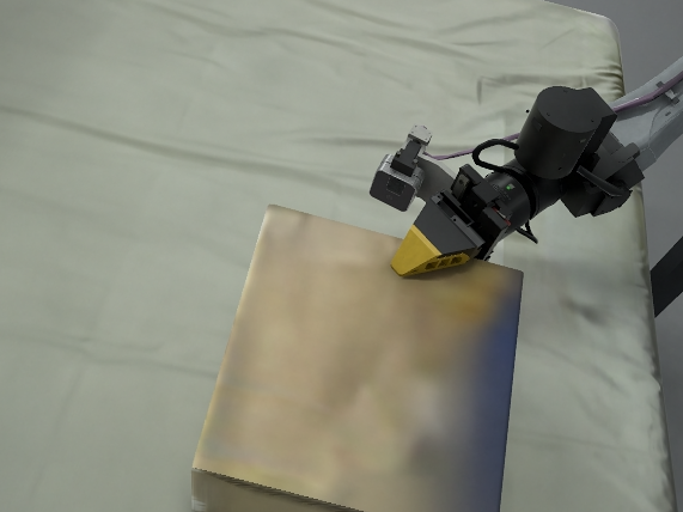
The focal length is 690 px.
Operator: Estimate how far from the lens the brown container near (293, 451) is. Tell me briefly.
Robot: Approximately 49.6cm.
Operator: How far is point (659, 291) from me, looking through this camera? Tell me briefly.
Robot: It's roughly 114.2cm from the lens.
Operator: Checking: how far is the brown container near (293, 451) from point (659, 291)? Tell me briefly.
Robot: Somewhere around 85.6cm.
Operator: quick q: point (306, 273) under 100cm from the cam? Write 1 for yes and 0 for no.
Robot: 1
